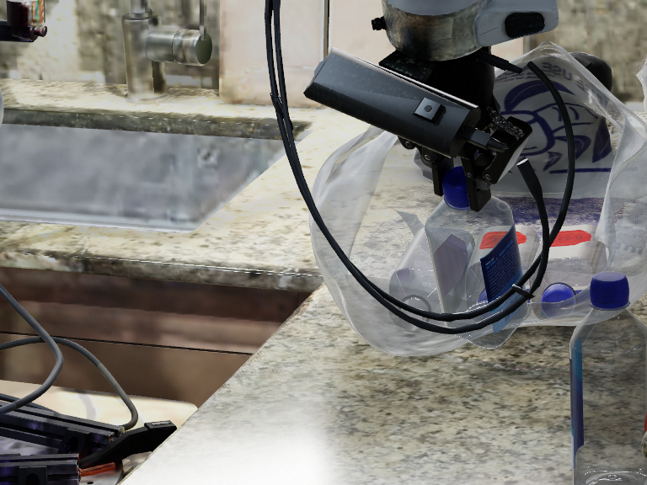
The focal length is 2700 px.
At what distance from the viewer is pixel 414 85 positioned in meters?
2.017

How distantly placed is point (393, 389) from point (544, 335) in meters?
0.183

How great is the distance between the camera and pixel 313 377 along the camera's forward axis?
2.459 metres

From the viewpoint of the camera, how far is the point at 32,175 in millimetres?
3355

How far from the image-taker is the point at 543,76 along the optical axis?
2.029 meters

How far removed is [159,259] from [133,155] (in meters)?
0.531

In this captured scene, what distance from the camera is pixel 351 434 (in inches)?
91.86

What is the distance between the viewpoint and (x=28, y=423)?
8.378 ft

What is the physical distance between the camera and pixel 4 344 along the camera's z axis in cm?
272.0

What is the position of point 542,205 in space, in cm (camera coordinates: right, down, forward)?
(16.2, -2.8, 198.5)

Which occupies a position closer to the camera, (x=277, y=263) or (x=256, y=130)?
(x=277, y=263)

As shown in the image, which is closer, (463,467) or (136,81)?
(463,467)

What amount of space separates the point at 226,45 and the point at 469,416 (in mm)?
1039

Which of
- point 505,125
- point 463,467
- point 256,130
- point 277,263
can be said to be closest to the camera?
point 505,125

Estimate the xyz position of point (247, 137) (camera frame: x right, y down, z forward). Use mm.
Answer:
(-91, -126, 3228)

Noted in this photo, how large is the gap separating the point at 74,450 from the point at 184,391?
1.082 ft

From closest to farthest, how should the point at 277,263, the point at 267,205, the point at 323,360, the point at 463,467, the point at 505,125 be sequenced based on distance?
the point at 505,125 < the point at 463,467 < the point at 323,360 < the point at 277,263 < the point at 267,205

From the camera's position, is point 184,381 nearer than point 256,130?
Yes

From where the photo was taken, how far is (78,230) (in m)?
2.885

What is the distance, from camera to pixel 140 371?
2855mm

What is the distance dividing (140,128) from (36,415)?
0.768 m

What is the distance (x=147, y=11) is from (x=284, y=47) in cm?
18.0

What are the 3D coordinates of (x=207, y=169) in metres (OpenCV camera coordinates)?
(-0.140, -0.088, 3.264)
